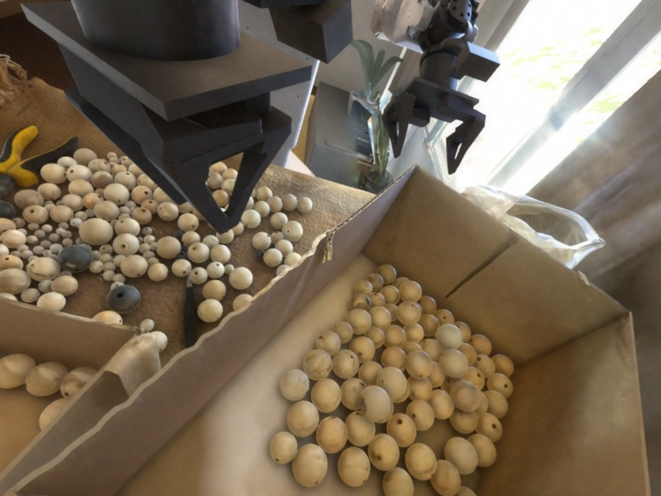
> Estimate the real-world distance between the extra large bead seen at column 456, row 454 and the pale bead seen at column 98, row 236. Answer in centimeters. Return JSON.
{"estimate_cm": 43.3}
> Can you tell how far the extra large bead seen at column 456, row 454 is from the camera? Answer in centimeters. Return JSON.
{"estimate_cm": 29.4}
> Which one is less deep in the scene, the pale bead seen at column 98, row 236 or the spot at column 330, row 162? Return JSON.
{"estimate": "pale bead seen at column 98, row 236"}
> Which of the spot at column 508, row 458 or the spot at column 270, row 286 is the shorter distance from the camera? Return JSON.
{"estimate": "spot at column 270, row 286"}
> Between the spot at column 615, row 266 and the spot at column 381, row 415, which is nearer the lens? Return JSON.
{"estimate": "spot at column 381, row 415"}
